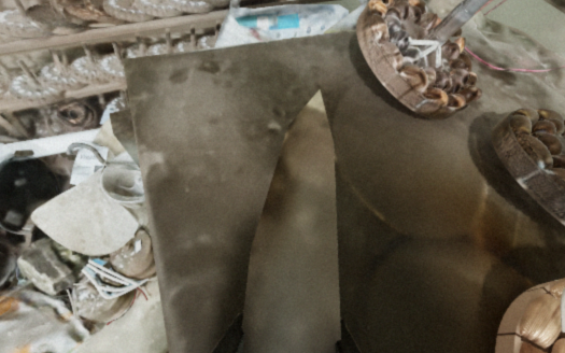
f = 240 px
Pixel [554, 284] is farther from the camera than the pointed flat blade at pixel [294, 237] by 4.2cm.
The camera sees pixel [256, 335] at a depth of 7.6cm.
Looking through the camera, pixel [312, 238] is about 9.5cm away.
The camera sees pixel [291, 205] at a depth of 10.5cm.
